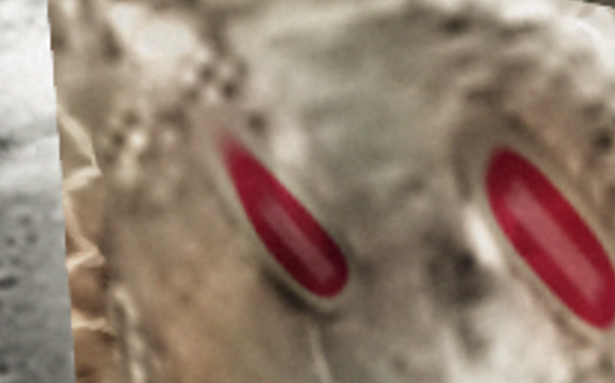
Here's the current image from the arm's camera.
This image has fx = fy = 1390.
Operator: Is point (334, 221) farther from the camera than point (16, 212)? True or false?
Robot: false
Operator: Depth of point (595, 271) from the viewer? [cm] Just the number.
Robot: 14.1
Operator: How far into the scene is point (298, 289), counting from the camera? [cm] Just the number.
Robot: 14.0
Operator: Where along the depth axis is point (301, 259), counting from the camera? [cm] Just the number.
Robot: 13.9
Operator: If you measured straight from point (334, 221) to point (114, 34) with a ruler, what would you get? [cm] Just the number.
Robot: 3.0
